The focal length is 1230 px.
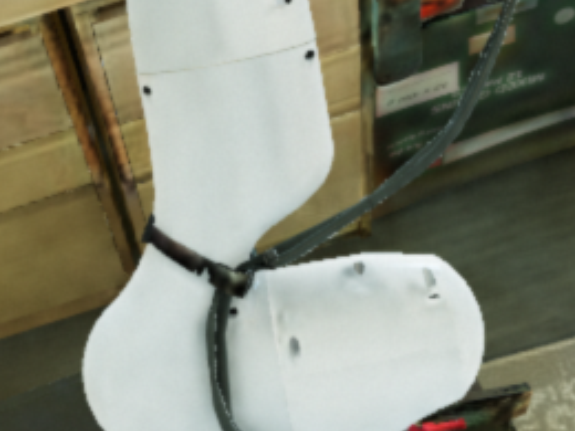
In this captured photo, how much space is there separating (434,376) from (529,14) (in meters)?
1.308

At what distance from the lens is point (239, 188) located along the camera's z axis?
0.711 meters

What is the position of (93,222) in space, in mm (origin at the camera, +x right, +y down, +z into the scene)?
(-317, 11, 1991)

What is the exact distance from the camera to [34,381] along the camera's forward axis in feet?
6.925

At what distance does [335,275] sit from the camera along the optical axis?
0.761 m

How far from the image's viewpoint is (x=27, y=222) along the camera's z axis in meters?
1.937

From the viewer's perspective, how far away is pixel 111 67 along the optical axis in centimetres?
167.5

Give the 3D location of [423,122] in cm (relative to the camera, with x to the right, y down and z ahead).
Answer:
(22.6, -15.5, 208.8)

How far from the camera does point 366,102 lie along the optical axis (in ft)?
6.303

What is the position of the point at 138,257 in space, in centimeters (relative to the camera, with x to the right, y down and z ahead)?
(-27.6, 7.8, 225.0)

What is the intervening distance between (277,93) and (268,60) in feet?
0.065

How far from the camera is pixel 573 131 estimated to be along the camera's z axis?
88.86 inches

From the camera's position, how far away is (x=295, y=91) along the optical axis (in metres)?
0.714

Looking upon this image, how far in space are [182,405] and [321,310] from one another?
4.02 inches

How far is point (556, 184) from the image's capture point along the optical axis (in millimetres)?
2248
